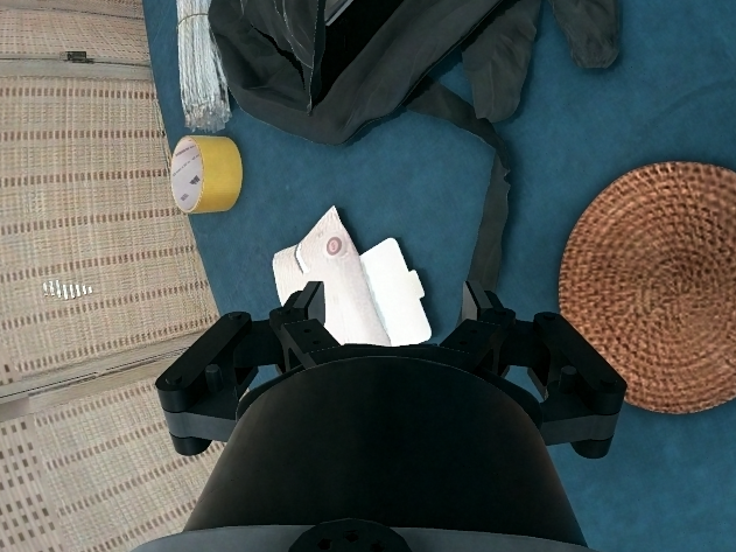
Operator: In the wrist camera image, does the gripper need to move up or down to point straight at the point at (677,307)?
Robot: down
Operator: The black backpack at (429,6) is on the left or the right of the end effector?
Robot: right
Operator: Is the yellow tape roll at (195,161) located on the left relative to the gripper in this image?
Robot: yes
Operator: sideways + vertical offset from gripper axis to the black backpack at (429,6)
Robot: right: 2.4 cm, up: 17.3 cm
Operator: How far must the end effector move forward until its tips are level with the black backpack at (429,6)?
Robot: 11.8 cm
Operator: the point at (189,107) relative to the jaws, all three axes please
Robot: left: 22.3 cm, up: 11.7 cm, forward: 24.5 cm
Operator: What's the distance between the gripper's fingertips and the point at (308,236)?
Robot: 18.9 cm
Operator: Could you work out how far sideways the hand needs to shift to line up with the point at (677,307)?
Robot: right: 16.5 cm
